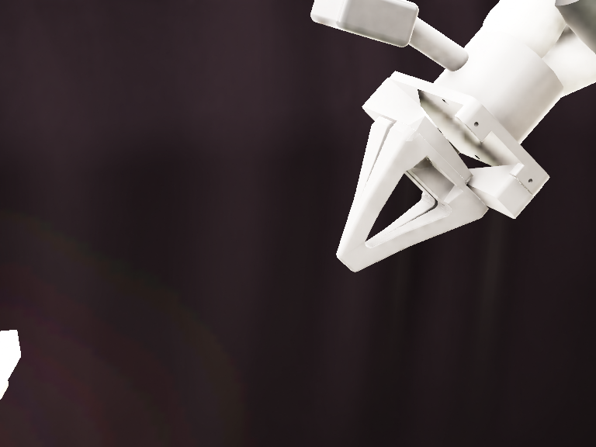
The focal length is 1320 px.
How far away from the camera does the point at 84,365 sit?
6.432 ft

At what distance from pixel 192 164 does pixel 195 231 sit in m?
0.113

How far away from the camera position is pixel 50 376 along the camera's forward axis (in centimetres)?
198.3

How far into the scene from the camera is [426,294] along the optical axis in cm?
191.7

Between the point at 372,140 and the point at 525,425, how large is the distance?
1429 millimetres

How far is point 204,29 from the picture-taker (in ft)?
5.654

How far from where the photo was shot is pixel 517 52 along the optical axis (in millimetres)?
687

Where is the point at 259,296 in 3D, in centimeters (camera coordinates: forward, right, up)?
(187.8, -5.5, -10.3)

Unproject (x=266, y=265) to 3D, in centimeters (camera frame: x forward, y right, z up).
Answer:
(184.6, -4.4, -5.9)

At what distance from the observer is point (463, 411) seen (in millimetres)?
2025

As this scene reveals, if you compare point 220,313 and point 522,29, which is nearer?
point 522,29

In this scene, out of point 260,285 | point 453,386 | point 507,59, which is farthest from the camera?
point 453,386

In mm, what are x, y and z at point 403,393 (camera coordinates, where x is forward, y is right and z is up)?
(2020, 161, -260)

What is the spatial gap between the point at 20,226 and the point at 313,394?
0.518 meters

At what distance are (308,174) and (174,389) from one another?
0.447 m

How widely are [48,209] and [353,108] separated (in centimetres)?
44.4

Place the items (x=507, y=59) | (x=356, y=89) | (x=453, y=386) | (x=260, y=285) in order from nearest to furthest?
(x=507, y=59)
(x=356, y=89)
(x=260, y=285)
(x=453, y=386)

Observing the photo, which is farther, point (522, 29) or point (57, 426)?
point (57, 426)

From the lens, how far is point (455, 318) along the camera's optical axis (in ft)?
6.270

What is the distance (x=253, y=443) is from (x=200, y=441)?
8.4 cm

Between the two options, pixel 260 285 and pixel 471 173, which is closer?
pixel 471 173

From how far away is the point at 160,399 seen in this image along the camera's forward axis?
2.024 m

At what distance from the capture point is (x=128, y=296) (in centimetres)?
188.6
